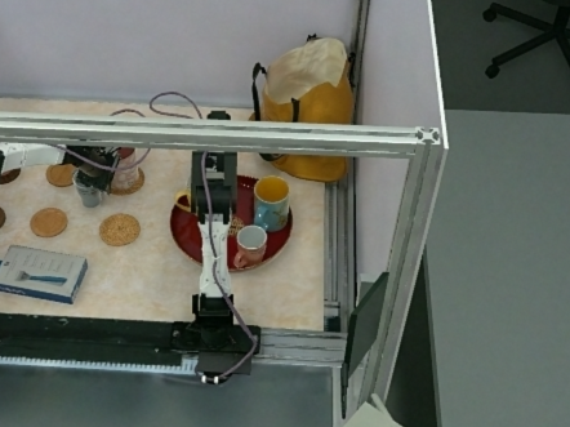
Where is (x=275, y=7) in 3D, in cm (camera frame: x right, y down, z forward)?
(-2.4, -52.1, 234.5)

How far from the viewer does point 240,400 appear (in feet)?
6.552

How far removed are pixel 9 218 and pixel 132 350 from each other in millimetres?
504

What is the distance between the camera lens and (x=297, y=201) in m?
2.356

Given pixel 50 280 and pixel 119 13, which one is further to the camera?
pixel 119 13

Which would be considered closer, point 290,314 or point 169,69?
point 290,314

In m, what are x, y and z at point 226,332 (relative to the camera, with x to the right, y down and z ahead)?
(-0.127, 0.257, 2.024)

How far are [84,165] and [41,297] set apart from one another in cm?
32.0

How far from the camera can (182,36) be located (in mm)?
2429

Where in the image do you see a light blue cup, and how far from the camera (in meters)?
[270,192], 2.293 meters

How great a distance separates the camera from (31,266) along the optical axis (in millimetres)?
2158

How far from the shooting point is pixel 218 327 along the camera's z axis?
200.7 centimetres

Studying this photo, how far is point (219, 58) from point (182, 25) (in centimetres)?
14.4

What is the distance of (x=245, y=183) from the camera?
7.806 ft

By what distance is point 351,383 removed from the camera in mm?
2033

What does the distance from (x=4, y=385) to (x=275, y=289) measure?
2.100 ft

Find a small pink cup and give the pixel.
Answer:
(252, 244)

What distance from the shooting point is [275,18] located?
2.373 m

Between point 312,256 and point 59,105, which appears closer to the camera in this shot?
point 312,256
